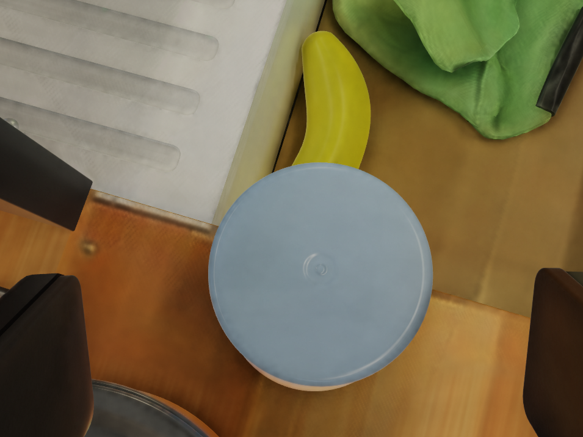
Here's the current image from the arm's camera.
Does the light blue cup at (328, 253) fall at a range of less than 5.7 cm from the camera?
no

